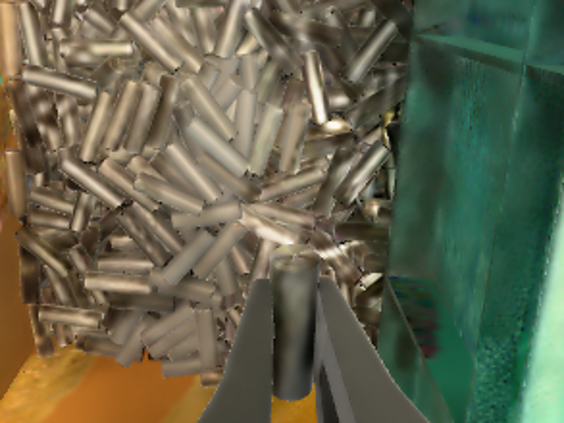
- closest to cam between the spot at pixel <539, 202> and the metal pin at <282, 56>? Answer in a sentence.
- For the spot at pixel <539, 202> versus the metal pin at <282, 56>, closer to the camera is the spot at pixel <539, 202>.
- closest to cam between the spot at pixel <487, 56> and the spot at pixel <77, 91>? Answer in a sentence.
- For the spot at pixel <487, 56> versus the spot at pixel <77, 91>, closer to the camera is the spot at pixel <487, 56>.
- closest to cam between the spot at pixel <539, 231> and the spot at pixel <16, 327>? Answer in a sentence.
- For the spot at pixel <539, 231> versus the spot at pixel <16, 327>, closer to the camera is the spot at pixel <539, 231>.
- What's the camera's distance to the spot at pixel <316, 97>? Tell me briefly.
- The depth of the spot at pixel <316, 97> is 31.4 centimeters.
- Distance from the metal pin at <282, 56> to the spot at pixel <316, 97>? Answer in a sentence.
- The vector from the spot at pixel <316, 97> to the metal pin at <282, 56> has a length of 2.6 centimeters.
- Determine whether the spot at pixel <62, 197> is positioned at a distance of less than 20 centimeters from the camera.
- Nope.
